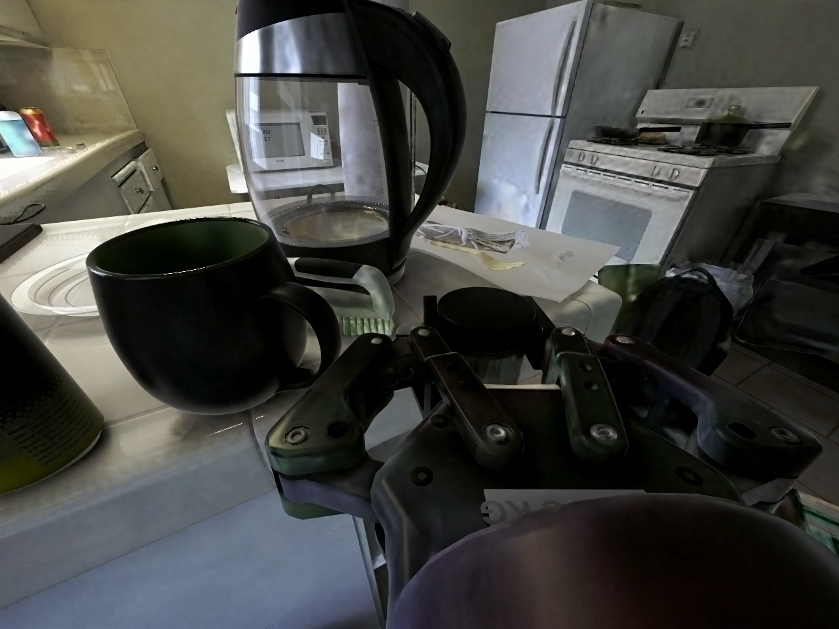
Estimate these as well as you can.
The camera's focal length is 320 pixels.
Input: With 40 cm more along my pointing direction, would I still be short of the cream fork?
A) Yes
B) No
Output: B) No
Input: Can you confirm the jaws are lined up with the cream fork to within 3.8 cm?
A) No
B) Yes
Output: A) No
